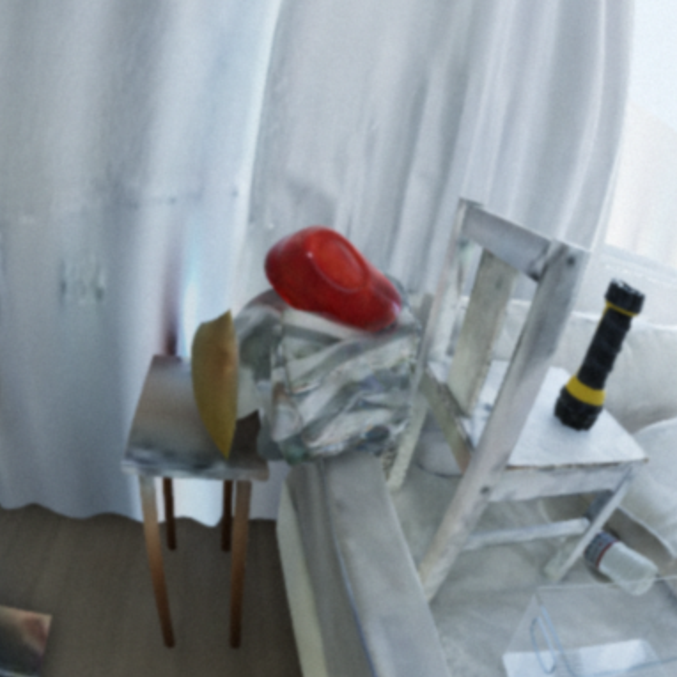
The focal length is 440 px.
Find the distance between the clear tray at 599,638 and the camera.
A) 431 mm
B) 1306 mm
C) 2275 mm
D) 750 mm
A)
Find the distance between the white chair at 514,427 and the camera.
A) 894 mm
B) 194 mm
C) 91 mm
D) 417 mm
D)
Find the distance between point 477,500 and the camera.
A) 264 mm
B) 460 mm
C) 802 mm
B)
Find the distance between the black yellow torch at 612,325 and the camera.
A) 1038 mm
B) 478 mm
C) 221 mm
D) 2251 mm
B)
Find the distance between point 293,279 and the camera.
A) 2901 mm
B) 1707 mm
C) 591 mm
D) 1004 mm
C)
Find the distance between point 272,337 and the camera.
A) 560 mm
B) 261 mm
A)
